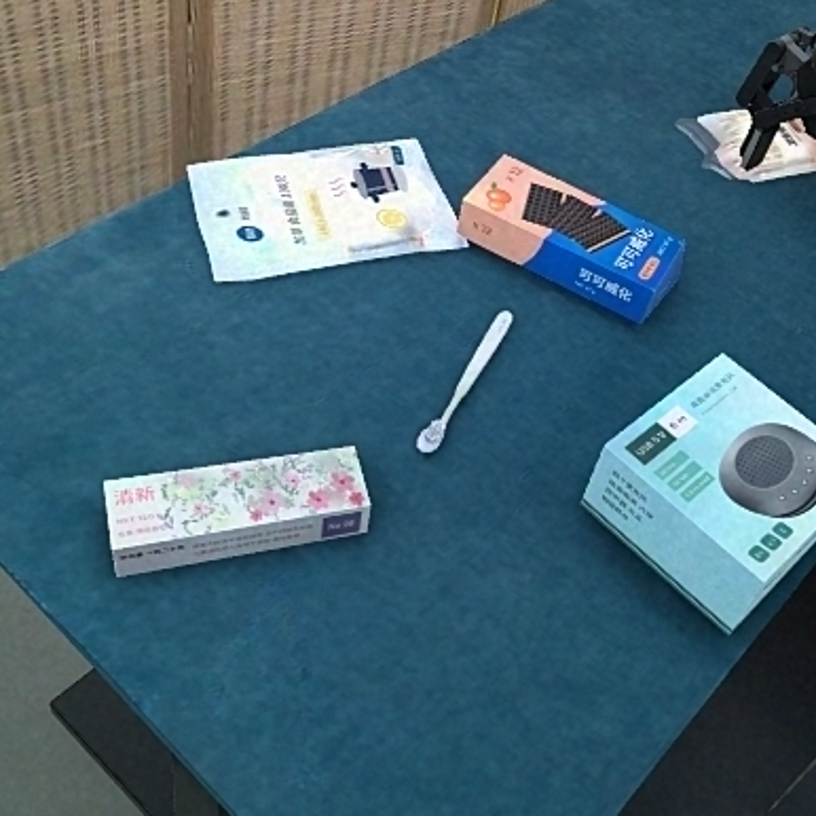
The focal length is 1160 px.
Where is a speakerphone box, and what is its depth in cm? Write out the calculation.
Location: (692, 461)
Opposite edges: (644, 414), (802, 555)
Apparent size = sqrt((802 - 644)**2 + (555 - 414)**2) = 212 px
Actual size ~ 17.1 cm
Depth = focal length * actual size / apparent size = 1160 * 17.1 / 212 = 93.6 cm
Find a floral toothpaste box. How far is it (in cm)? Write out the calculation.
Location: (322, 504)
Opposite edges: (110, 529), (367, 492)
Apparent size = sqrt((367 - 110)**2 + (529 - 492)**2) = 260 px
Actual size ~ 19.7 cm
Depth = focal length * actual size / apparent size = 1160 * 19.7 / 260 = 87.9 cm
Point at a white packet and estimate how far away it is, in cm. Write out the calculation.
Location: (305, 204)
Opposite edges: (198, 225), (441, 189)
Apparent size = sqrt((441 - 198)**2 + (225 - 189)**2) = 246 px
Actual size ~ 25.7 cm
Depth = focal length * actual size / apparent size = 1160 * 25.7 / 246 = 121.2 cm
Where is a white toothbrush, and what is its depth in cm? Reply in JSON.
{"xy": [428, 444], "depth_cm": 101.5}
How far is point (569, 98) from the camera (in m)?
1.420
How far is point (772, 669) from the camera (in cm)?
157.7
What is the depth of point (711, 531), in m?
0.912
